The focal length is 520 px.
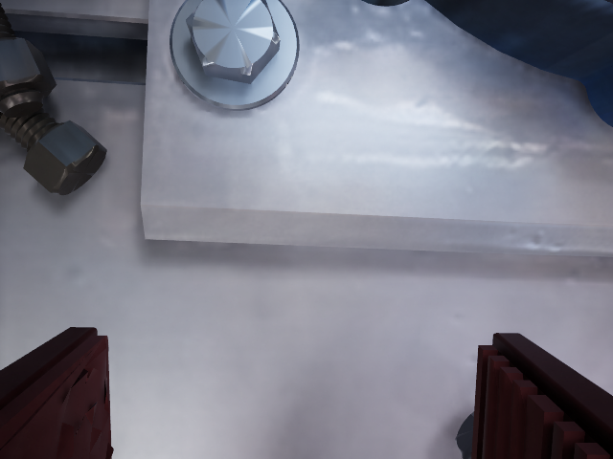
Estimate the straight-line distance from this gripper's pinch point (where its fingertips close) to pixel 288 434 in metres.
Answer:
0.096

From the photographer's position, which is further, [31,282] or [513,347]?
[31,282]

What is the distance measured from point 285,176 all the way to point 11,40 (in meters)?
0.075

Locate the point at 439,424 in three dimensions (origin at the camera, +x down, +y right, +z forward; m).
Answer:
(0.062, 0.042, 0.167)

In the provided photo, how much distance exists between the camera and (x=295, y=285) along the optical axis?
163 millimetres

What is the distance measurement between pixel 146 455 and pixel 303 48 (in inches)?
5.03

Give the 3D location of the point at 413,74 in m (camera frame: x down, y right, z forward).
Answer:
(-0.041, 0.028, 0.138)

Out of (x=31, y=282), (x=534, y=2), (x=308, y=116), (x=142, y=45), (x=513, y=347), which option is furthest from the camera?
(x=142, y=45)

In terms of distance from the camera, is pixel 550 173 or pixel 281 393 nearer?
pixel 550 173

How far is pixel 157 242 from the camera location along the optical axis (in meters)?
0.159

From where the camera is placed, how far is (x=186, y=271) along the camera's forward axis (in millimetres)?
160

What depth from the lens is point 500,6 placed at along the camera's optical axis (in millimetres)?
119

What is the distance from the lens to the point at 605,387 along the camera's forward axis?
17.2 centimetres

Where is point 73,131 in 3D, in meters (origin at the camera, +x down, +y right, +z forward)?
(-0.027, -0.063, 0.142)

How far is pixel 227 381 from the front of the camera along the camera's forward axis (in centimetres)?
16.1

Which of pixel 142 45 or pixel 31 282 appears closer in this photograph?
pixel 31 282

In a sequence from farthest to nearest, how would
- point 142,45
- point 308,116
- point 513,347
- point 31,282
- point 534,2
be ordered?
point 142,45
point 31,282
point 308,116
point 534,2
point 513,347

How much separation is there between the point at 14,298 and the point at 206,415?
2.64 inches

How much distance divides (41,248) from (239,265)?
0.193 ft

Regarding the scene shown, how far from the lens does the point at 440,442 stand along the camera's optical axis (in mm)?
167

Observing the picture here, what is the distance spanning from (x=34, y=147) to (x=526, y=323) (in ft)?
0.509

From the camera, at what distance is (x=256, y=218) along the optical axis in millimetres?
136

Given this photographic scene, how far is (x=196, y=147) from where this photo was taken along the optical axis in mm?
133

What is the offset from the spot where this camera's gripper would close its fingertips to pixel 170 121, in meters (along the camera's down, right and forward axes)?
(-0.053, -0.033, 0.057)

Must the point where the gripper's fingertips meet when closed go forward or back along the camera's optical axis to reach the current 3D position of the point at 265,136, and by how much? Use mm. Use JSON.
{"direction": "forward", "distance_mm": 59}

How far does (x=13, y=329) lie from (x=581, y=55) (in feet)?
0.561

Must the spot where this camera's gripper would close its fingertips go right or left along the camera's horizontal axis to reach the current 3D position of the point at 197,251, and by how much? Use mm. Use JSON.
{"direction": "left", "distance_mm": 32}
